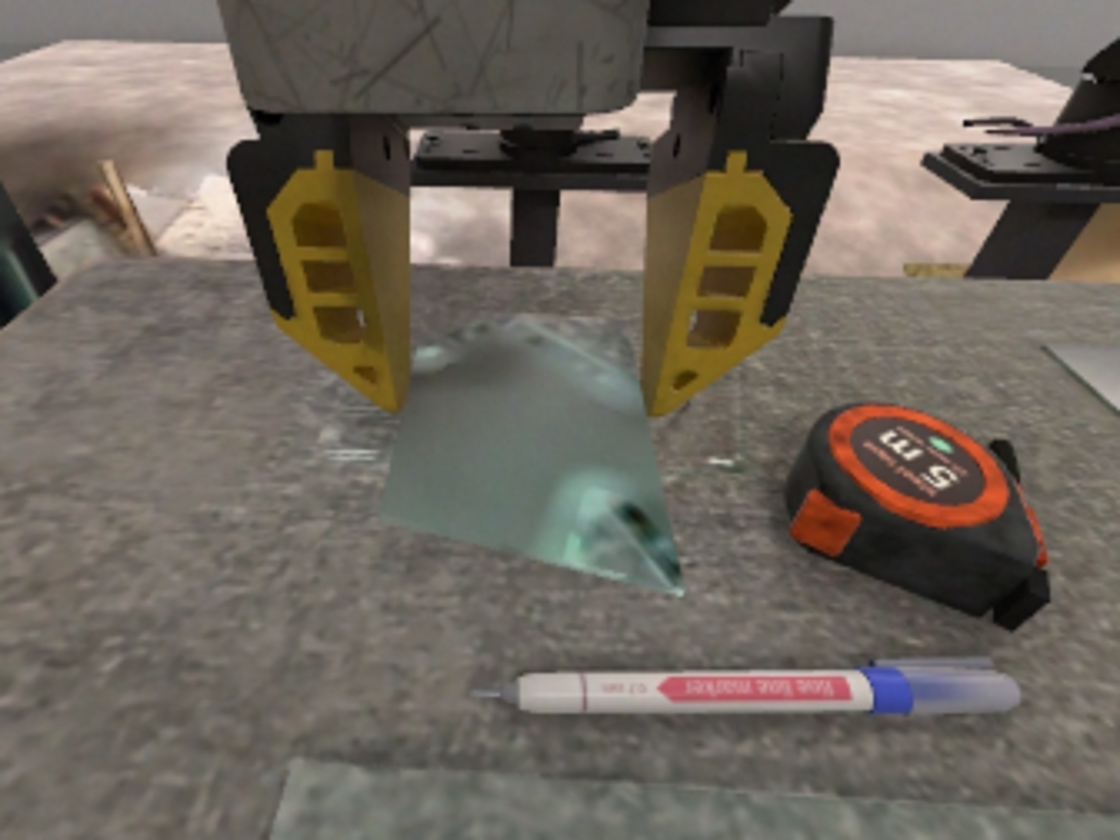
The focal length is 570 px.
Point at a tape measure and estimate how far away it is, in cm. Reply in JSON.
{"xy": [955, 531], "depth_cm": 16.7}
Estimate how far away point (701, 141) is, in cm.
11.6
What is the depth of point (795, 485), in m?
0.203
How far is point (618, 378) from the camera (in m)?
0.163
